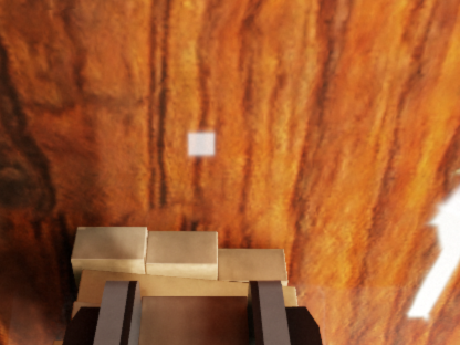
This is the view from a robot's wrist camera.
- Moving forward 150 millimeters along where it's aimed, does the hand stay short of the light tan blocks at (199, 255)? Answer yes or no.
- No.
